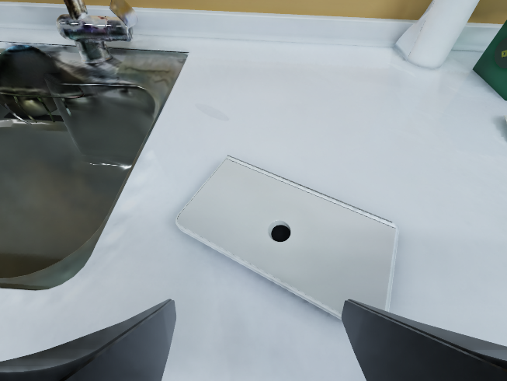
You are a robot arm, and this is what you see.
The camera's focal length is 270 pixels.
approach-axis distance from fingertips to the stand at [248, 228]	11 centimetres
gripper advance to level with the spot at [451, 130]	28 centimetres
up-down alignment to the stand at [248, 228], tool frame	4 centimetres down
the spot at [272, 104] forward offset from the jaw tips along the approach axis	33 centimetres
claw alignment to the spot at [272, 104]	5 centimetres right; 2 centimetres up
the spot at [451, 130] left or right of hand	right
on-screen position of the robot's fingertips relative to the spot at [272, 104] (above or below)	below
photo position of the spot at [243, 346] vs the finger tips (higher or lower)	lower
